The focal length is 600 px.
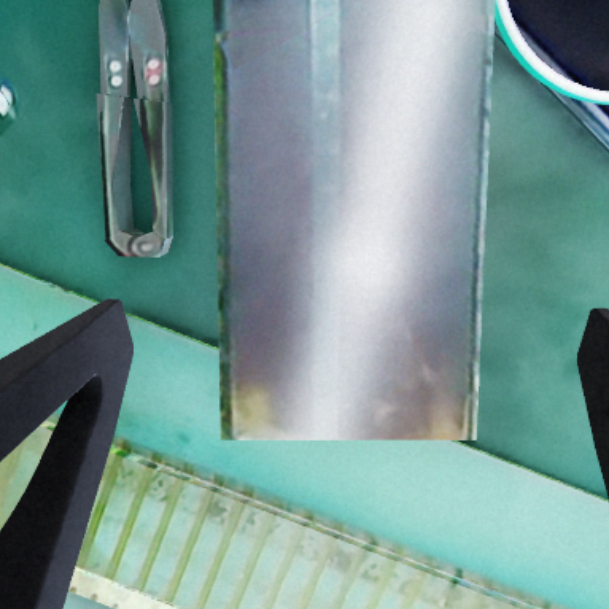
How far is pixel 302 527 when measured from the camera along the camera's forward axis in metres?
0.233

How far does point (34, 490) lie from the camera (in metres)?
0.106

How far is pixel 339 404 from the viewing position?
16.6 centimetres

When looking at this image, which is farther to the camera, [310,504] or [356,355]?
[310,504]

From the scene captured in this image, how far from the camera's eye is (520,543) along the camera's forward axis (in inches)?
9.14

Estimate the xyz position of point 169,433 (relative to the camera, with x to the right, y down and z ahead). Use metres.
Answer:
(-0.049, 0.046, 0.232)

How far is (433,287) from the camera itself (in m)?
0.155

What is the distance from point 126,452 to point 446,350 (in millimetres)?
135

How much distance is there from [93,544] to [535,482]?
166 millimetres

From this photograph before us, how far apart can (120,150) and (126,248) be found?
3.3 cm

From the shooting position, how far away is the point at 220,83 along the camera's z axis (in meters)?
0.146

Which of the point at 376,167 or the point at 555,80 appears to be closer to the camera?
the point at 376,167

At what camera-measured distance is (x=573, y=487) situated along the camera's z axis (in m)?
0.226

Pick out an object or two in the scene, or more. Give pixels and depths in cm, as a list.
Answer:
- brown flat plate [358, 86]: 14.4 cm
- thread snips [118, 42]: 19.4 cm

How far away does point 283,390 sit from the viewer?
166 millimetres

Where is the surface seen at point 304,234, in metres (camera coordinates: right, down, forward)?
(0.000, -0.019, 0.154)

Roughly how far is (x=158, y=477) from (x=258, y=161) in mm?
135

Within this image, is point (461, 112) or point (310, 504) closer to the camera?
point (461, 112)
